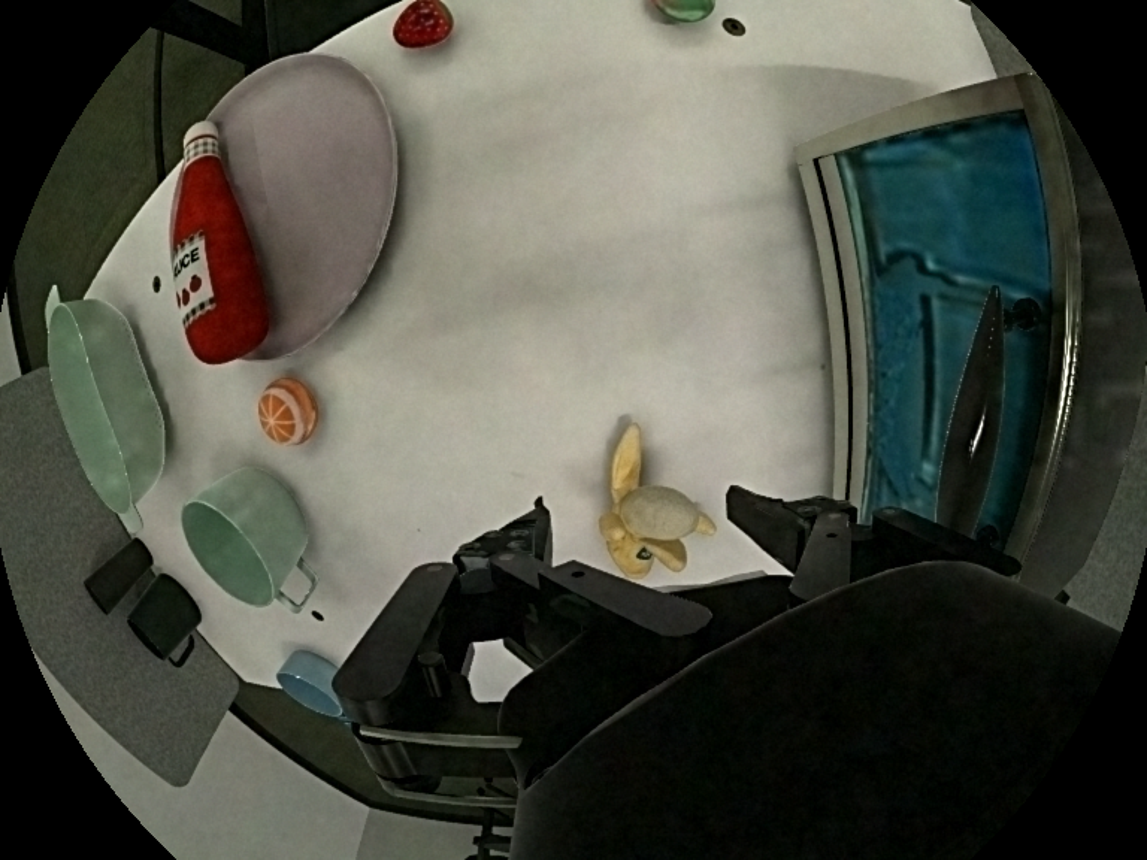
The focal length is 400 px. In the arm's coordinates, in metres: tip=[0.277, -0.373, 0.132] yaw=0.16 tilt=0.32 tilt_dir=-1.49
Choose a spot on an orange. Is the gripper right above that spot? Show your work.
Orange: pixel (287, 414)
Going straight down, the gripper lands at: (616, 417)
Gap right in the image: about -0.258 m
Gap up in the image: about 0.040 m
Image right, in the arm's axes = (cos(yaw), sin(yaw)) = (cos(0.16), sin(0.16)) = (0.987, 0.159)
Image up, in the arm's axes = (-sin(yaw), cos(yaw)) = (-0.159, 0.987)
Move = gap right * image right + gap up * image up = -0.258 * (0.987, 0.159) + 0.040 * (-0.159, 0.987) = (-0.261, -0.002) m
Target = tip + move = (0.277, -0.373) + (-0.261, -0.002) = (0.016, -0.375) m
Distance to move = sqrt((-0.261)^2 + (-0.002)^2) = 0.261 m
Lined up (within 0.02 m)? 0.261 >= 0.02, so no
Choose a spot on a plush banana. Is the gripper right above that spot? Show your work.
Plush banana: pixel (632, 530)
Going straight down, the gripper lands at: (616, 417)
Gap right in the image: about 0.005 m
Gap up in the image: about -0.071 m
Image right, in the arm's axes = (cos(yaw), sin(yaw)) = (cos(0.16), sin(0.16)) = (0.987, 0.159)
Image up, in the arm's axes = (-sin(yaw), cos(yaw)) = (-0.159, 0.987)
Move = gap right * image right + gap up * image up = 0.005 * (0.987, 0.159) + (-0.071) * (-0.159, 0.987) = (0.016, -0.069) m
Target = tip + move = (0.277, -0.373) + (0.016, -0.069) = (0.293, -0.442) m
Distance to move = sqrt(0.016^2 + (-0.069)^2) = 0.071 m
Lined up (within 0.02 m)? 0.071 >= 0.02, so no
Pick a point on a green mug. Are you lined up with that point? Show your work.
Green mug: pixel (247, 506)
Going straight down, the gripper lands at: (616, 417)
Gap right in the image: about -0.327 m
Gap up in the image: about -0.032 m
Image right, in the arm's axes = (cos(yaw), sin(yaw)) = (cos(0.16), sin(0.16)) = (0.987, 0.159)
Image up, in the arm's axes = (-sin(yaw), cos(yaw)) = (-0.159, 0.987)
Move = gap right * image right + gap up * image up = -0.327 * (0.987, 0.159) + (-0.032) * (-0.159, 0.987) = (-0.318, -0.084) m
Target = tip + move = (0.277, -0.373) + (-0.318, -0.084) = (-0.041, -0.457) m
Distance to move = sqrt((-0.318)^2 + (-0.084)^2) = 0.329 m
Lined up (within 0.02 m)? 0.329 >= 0.02, so no
